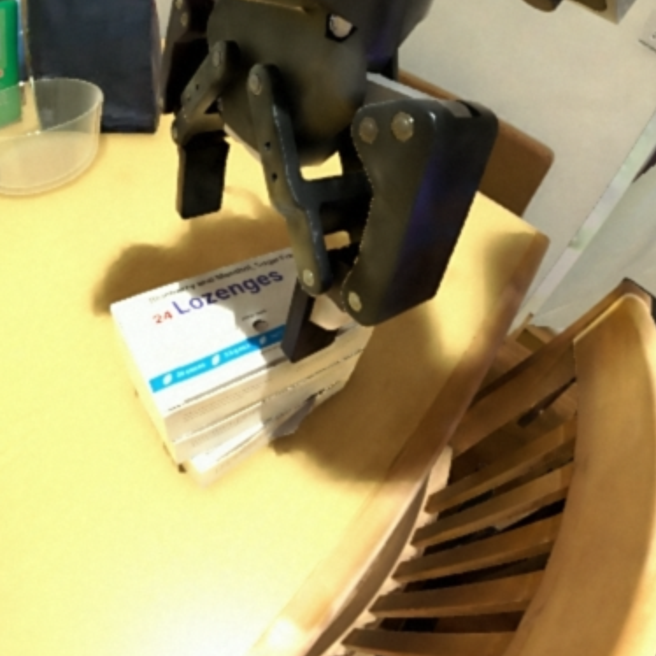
the wooden chair at column 609, row 572 depth value (m) = 0.16
camera range to point column 192, row 307 (m) = 0.20
range to the clear bowl at column 65, row 130 (m) = 0.32
depth excess of point column 16, row 304 over the small white box at column 206, row 463 (m) = 0.06
